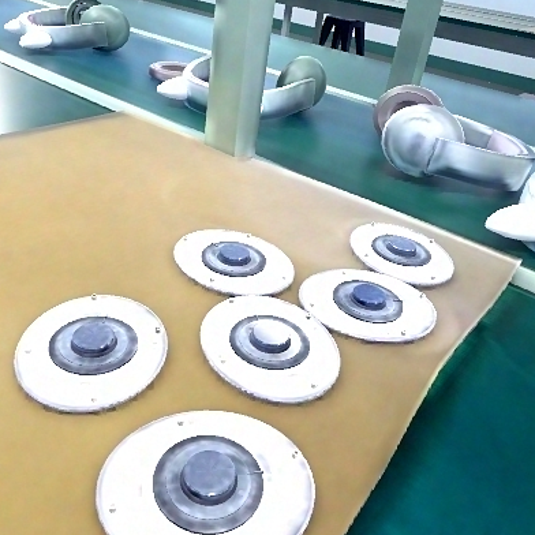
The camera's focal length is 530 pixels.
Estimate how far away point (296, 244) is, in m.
0.45
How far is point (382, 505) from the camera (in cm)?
25.5
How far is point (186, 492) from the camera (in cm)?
23.5
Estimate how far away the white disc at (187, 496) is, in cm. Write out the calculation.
Real size ≈ 9.7 cm
Endpoints: (95, 496), (314, 496)
Size in pixels = 314 − 95 = 219 px
Distance = focal length × real size ÷ size in pixels = 530 × 9.7 ÷ 219 = 23.5 cm
